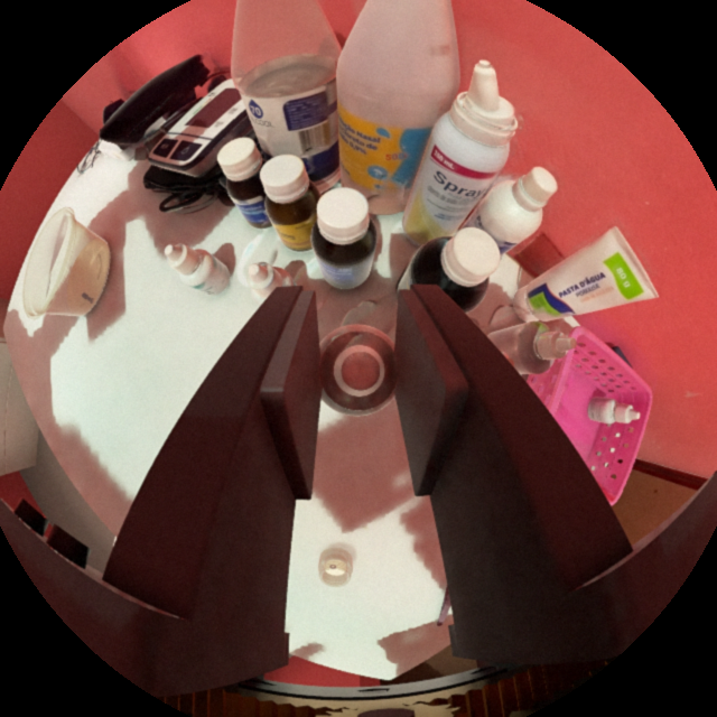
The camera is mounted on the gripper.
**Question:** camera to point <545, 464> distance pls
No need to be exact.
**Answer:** 2 cm

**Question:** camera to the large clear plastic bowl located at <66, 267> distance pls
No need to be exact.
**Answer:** 14 cm

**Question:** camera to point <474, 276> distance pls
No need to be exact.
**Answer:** 12 cm

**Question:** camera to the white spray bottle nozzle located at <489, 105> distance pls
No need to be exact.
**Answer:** 7 cm

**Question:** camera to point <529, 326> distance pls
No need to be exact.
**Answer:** 15 cm

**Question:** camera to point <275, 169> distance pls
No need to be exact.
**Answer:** 13 cm

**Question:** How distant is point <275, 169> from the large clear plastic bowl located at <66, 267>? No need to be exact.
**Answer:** 22 cm

